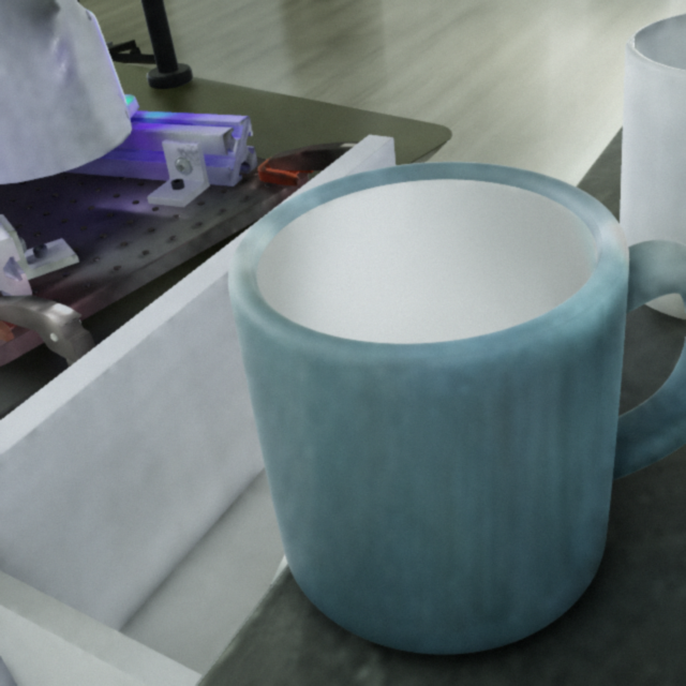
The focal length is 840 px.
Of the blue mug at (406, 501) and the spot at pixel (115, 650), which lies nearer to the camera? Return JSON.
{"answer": "blue mug at (406, 501)"}
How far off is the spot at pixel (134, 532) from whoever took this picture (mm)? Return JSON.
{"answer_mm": 417}
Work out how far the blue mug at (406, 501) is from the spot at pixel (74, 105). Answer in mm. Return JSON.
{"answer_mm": 521}
